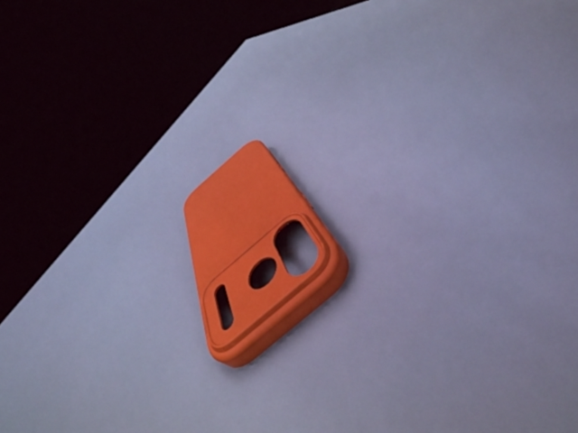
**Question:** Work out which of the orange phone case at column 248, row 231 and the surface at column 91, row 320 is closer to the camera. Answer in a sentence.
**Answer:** It's the orange phone case at column 248, row 231.

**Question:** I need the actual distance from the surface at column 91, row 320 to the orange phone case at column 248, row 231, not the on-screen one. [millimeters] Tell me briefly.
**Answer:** Around 161 millimeters, point to point.

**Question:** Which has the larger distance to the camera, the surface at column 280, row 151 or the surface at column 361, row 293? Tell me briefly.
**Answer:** The surface at column 280, row 151, by depth.

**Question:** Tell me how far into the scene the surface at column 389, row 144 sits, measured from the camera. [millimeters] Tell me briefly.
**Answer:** Approximately 191 millimeters.

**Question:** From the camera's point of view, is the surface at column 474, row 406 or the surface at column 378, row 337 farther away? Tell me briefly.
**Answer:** the surface at column 378, row 337

